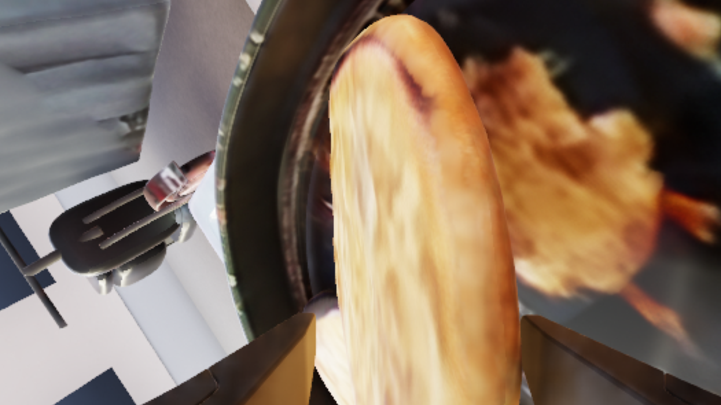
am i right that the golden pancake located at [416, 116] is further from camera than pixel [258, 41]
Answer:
No.
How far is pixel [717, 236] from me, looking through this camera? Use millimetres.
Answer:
144 millimetres.
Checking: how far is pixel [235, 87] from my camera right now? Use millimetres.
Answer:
200 millimetres.
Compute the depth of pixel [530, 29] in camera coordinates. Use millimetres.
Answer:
154 millimetres.
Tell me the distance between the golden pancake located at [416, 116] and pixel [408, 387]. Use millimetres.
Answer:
72 millimetres.
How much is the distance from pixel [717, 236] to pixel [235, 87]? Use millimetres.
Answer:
195 millimetres.
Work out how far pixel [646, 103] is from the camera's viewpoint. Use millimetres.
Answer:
140 millimetres.
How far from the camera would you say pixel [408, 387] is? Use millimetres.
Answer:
120 millimetres.
